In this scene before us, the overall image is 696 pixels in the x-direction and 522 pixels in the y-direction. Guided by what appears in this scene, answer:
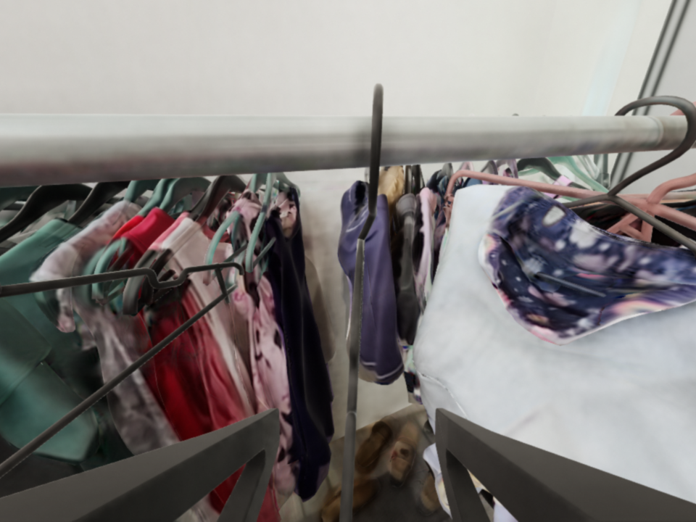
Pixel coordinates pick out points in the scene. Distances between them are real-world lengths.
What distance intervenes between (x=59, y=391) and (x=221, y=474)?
0.372 m

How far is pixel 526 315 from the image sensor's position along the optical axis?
22.7 cm

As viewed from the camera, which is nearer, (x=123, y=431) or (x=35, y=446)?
(x=35, y=446)

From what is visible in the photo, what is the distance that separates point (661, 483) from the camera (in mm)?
197

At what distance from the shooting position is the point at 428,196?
43.9 cm

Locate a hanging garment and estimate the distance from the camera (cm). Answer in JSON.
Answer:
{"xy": [299, 333], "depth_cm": 50.5}

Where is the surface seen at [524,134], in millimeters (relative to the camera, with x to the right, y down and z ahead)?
(95, -68, 143)

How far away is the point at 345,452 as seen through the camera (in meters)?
0.101

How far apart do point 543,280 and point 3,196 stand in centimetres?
62.6

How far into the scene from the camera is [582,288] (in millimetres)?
228

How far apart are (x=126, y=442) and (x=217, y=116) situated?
1.504 feet

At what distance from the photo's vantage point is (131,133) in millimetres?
105

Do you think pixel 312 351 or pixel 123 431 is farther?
pixel 312 351

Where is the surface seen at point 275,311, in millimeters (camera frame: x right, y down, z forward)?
(-107, 77, 445)

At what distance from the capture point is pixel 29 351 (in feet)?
0.975

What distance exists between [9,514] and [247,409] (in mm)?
509

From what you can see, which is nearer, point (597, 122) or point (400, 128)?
point (400, 128)

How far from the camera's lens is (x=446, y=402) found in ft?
1.251
